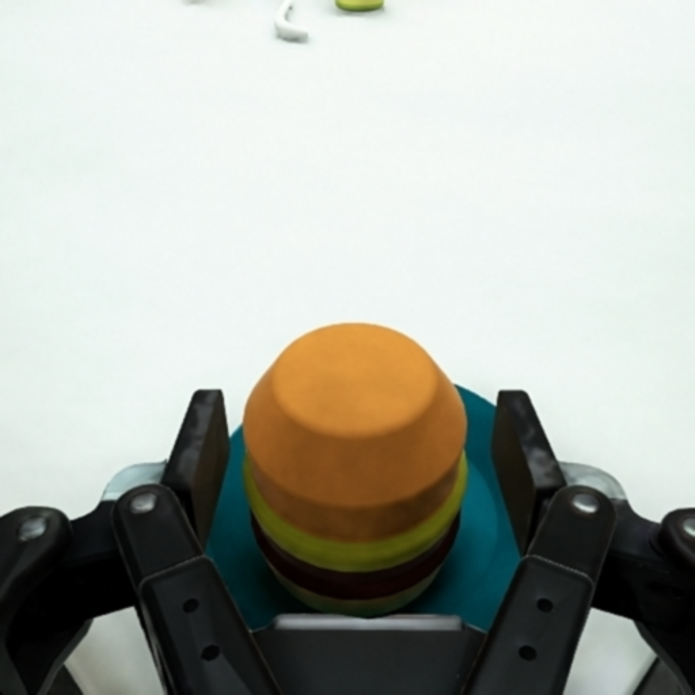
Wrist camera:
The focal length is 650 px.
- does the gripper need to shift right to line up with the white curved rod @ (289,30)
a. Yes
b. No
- b
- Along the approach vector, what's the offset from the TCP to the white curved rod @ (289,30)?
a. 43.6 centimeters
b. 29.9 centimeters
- a
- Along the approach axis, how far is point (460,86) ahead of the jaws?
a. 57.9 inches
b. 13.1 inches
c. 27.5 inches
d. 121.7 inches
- b
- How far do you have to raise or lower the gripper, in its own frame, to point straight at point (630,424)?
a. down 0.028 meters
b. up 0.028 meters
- a
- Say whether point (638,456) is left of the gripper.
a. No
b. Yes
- a
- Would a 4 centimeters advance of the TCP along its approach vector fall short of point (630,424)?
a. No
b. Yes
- a
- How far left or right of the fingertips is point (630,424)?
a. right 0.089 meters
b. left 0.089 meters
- a
